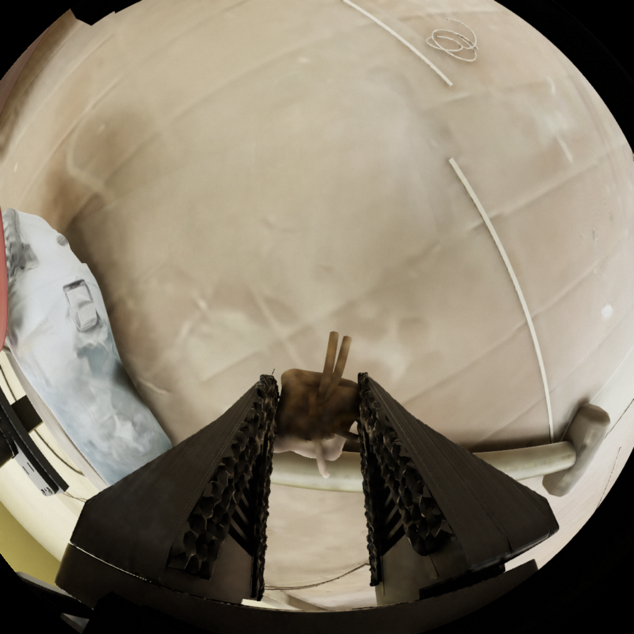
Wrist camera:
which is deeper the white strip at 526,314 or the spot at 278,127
white strip at 526,314
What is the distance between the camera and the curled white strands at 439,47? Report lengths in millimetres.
96
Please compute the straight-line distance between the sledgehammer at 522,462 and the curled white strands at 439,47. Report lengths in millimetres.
297
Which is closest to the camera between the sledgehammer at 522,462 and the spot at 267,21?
spot at 267,21
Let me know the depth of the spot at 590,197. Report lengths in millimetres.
122
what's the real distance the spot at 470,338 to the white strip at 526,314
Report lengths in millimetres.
46
